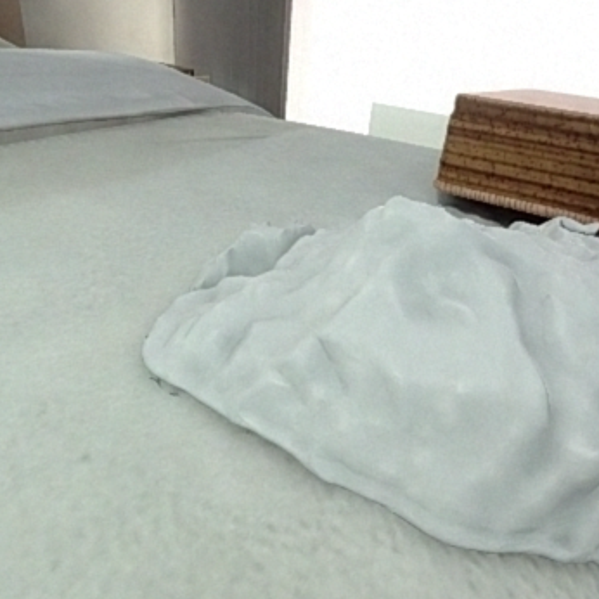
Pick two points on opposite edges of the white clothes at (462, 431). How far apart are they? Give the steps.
Actual size ≈ 16.0 cm
Opposite edges: (447, 545), (490, 226)
Size in pixels = √((490 - 447)² + (545 - 226)²) = 322 px
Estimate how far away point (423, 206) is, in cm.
26.3
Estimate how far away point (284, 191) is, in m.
0.649
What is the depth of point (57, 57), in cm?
114.8
